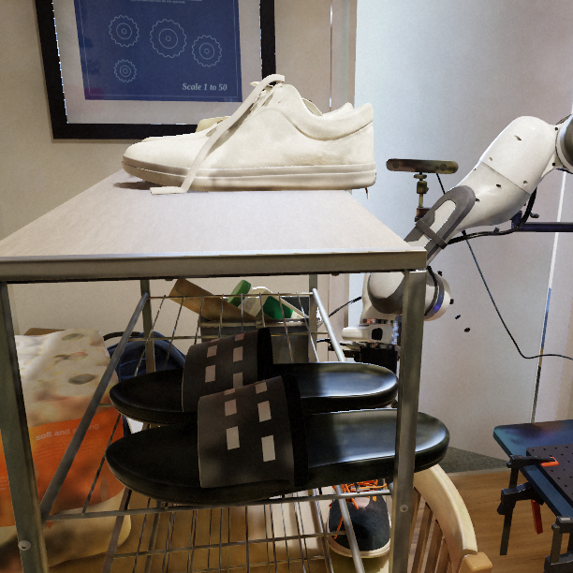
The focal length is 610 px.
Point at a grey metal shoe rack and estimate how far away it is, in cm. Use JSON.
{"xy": [119, 211], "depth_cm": 57.6}
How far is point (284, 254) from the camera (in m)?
0.415
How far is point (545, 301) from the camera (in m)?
2.462
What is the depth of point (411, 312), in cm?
44.2
